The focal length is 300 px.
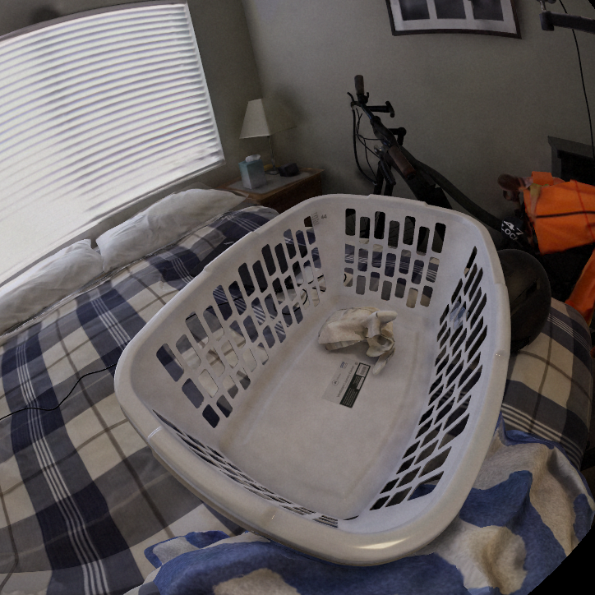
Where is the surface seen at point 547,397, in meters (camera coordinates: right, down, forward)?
(0.498, 0.207, 0.418)

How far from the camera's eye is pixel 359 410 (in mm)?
498

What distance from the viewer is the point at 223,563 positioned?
14.3 centimetres

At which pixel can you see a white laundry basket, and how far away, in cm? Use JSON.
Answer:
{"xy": [301, 403], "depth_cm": 52.0}

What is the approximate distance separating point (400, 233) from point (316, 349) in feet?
0.985

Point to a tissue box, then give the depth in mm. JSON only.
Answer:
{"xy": [256, 179], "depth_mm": 1573}

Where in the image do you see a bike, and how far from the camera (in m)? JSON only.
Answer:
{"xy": [416, 177], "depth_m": 1.088}

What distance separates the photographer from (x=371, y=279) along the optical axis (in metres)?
0.757

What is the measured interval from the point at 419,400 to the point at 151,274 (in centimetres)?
84.2

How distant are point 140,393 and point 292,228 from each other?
41.4cm

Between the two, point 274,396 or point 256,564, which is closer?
point 256,564

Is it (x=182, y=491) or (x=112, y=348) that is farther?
(x=112, y=348)

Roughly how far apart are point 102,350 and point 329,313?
58.7cm

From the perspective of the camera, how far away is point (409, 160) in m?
1.113

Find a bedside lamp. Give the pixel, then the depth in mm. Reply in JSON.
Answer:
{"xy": [260, 117], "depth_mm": 1478}

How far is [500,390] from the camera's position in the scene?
22.9cm

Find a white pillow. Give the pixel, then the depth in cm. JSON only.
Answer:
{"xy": [6, 304], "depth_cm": 71.0}

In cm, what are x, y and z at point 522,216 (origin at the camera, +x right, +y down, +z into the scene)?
(82.4, -25.5, 82.9)

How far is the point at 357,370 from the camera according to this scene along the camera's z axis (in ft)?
1.857

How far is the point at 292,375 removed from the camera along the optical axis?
57.3 cm

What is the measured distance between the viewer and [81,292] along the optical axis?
0.862 m

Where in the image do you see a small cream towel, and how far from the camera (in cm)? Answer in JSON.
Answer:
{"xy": [347, 320], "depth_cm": 57.0}

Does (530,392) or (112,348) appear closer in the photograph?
(530,392)
